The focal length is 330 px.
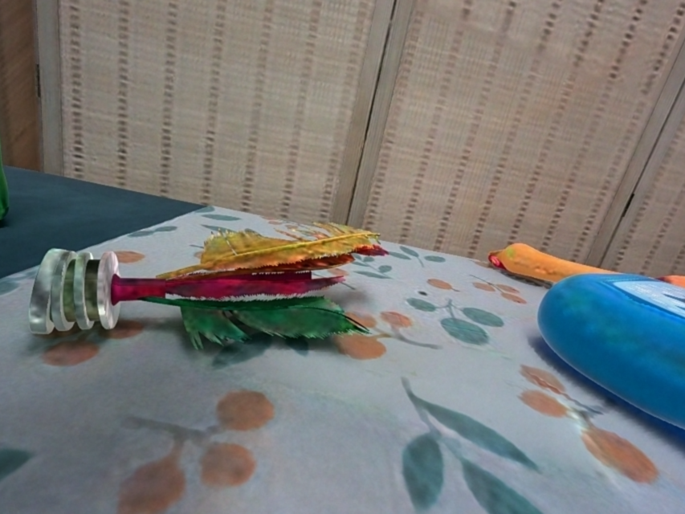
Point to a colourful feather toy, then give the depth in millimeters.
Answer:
(87,279), 143 millimeters

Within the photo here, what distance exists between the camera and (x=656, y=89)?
560 mm

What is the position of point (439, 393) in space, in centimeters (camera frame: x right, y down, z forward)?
(4.8, 6.9, 16.8)

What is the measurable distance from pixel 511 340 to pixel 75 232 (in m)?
0.361

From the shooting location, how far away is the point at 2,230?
24.1 centimetres

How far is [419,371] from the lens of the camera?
7.17 inches

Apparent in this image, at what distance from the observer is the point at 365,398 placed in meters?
0.152

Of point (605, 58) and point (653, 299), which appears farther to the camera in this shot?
point (605, 58)

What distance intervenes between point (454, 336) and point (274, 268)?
0.134 metres

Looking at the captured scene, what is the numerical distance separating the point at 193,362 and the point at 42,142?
0.562m

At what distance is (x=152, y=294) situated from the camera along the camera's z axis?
0.163 m

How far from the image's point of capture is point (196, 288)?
0.171 m

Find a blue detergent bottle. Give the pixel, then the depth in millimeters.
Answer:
(676, 336), 170 millimeters

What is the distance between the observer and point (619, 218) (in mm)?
624

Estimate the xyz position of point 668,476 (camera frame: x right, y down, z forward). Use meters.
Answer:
(0.139, 0.094, 0.148)

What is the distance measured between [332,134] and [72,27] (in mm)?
397

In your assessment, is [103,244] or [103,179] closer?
[103,244]

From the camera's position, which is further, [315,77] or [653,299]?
[315,77]

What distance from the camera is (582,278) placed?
22.4cm
